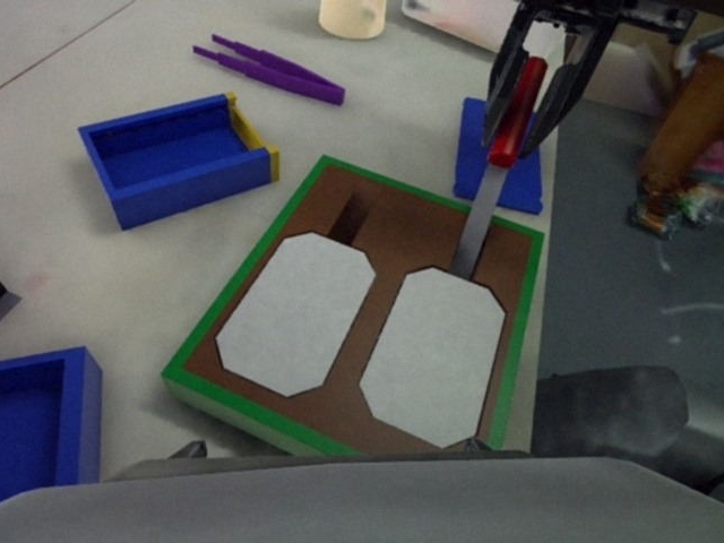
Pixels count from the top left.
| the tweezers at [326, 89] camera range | 0.353 metres. |
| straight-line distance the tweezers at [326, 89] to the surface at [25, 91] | 0.217 metres. |
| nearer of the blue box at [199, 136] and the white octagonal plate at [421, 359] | The white octagonal plate. |
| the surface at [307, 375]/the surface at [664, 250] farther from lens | The surface at [664, 250]. |
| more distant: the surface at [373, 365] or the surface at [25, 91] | The surface at [25, 91]. |
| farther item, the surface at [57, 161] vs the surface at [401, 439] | The surface at [57, 161]. |
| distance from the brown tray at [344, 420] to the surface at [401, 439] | 0.024 metres. |
